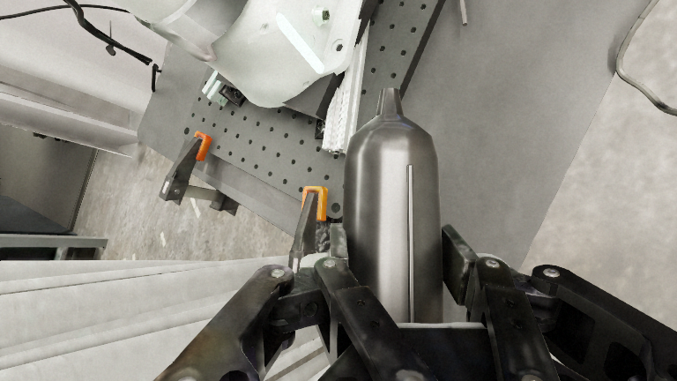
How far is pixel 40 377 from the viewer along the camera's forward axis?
477 millimetres

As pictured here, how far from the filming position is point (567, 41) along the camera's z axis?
0.296 metres

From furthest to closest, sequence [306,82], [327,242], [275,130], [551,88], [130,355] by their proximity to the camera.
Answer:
[130,355], [275,130], [327,242], [306,82], [551,88]

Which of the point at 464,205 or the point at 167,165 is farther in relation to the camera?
the point at 167,165

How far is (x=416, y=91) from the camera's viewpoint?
35.5 cm

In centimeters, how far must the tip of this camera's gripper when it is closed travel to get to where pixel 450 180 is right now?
17.8

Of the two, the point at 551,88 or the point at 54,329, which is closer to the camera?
the point at 551,88

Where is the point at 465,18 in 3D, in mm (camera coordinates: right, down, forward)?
(120, -162, 318)

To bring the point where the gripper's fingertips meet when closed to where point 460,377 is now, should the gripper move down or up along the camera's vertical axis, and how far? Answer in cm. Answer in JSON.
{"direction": "down", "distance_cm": 1.9}

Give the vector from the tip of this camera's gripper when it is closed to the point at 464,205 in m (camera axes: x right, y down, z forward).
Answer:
(0.093, -0.011, 0.145)

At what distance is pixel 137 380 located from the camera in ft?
1.889

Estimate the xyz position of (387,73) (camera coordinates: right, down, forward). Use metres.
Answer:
(0.052, -0.124, 0.356)

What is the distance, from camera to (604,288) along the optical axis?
0.875m

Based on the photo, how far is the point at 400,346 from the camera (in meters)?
0.079

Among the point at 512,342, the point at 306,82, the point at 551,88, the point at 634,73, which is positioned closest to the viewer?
the point at 512,342

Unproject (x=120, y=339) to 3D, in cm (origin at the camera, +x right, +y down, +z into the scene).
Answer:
(-39.5, 26.9, 61.0)

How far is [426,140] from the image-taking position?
152 mm

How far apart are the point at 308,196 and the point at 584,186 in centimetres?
91.5

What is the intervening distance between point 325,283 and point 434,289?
0.188ft

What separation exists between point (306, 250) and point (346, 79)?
180 mm

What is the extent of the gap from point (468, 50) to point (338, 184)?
0.188 meters

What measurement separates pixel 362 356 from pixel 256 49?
0.285 meters

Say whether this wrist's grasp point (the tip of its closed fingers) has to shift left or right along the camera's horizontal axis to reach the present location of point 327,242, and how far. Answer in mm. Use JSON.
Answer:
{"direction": "left", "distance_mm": 37}

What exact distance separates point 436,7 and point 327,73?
0.431 ft

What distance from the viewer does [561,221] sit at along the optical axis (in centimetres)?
94.3

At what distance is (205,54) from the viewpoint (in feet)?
0.963

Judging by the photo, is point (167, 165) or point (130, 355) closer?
point (130, 355)
